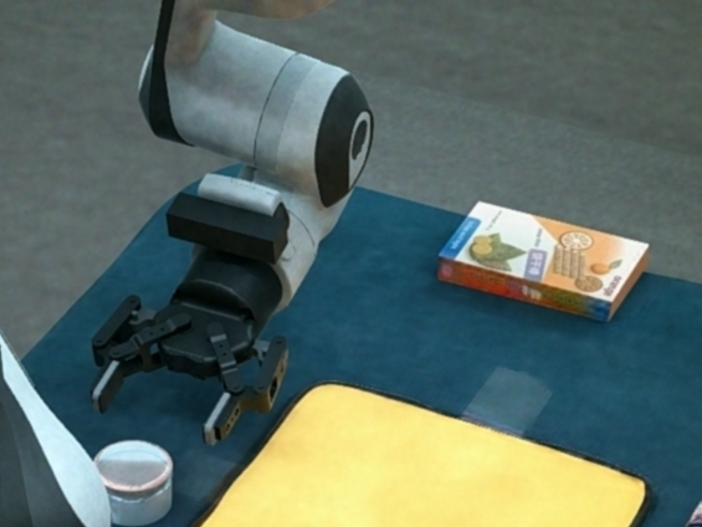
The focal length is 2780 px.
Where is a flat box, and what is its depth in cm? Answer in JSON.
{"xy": [538, 274], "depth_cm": 231.1}
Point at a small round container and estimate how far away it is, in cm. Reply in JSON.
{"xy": [122, 508], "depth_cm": 206.7}
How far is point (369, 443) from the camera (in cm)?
215.6
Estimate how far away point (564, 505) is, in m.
2.094
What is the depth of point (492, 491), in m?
2.107
